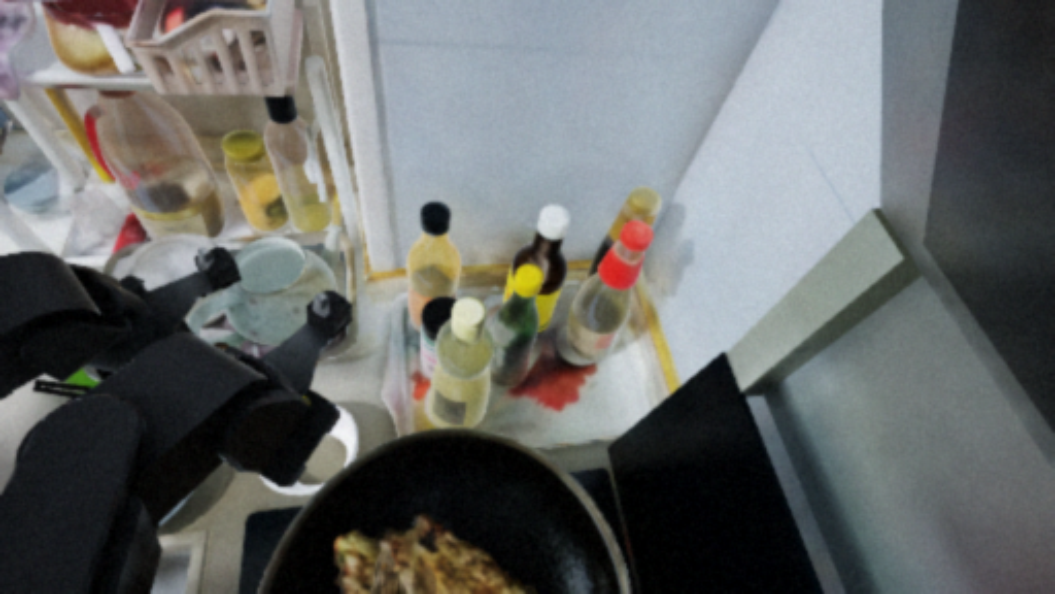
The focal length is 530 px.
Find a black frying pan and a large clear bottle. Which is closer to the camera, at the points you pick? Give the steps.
Black frying pan: at (491, 491), depth ≈ 57.4 cm
Large clear bottle: at (174, 182), depth ≈ 68.4 cm
Comparison: 57.4 < 68.4
Closer: black frying pan
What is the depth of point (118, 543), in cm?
23.2
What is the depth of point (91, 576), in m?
0.215
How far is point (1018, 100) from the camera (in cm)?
13.5
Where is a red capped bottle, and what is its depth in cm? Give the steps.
Location: (594, 333)
Opposite edges: (580, 288), (628, 312)
Span in pixels = √((628 − 580)² + (312 − 288)²) = 54 px
True span ≈ 6.8 cm
Distance = focal length × true span ÷ span in pixels = 530 × 6.8 ÷ 54 = 66.7 cm
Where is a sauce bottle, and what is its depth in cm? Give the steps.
Location: (433, 267)
Opposite edges: (407, 283), (456, 283)
Span in pixels = 456 − 407 = 49 px
True span ≈ 5.9 cm
Distance = focal length × true span ÷ span in pixels = 530 × 5.9 ÷ 49 = 63.8 cm
